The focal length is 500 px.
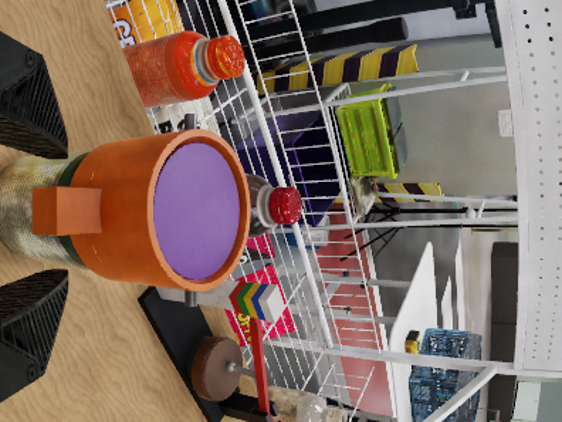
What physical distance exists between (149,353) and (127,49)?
28.2 centimetres

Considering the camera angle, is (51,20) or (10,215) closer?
(10,215)

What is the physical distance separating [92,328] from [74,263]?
12.2 cm

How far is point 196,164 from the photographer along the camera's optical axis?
22.0 centimetres

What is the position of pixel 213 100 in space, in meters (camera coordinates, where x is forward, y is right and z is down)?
(1.980, -0.271, -0.454)

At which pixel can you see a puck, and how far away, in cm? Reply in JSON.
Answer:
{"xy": [205, 367], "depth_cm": 40.9}

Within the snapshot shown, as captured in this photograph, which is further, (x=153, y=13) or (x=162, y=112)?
(x=162, y=112)

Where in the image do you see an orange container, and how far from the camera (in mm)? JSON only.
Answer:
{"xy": [122, 206], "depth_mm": 198}

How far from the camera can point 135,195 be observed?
0.194m

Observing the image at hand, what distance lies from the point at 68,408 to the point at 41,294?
219mm

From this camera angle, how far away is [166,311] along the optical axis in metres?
0.408

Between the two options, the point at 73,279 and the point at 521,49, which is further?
the point at 521,49

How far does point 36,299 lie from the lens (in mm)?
149

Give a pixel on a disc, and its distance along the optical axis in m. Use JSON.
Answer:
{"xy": [213, 209], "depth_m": 0.232}

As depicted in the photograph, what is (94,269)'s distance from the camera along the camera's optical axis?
22.8 centimetres

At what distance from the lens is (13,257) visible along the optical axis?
289 mm

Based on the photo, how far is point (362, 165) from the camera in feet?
6.448

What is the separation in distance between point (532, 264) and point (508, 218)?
1295 millimetres

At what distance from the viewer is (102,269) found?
0.732 ft

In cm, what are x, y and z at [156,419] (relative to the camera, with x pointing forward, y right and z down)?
(40.4, -10.8, 18.6)
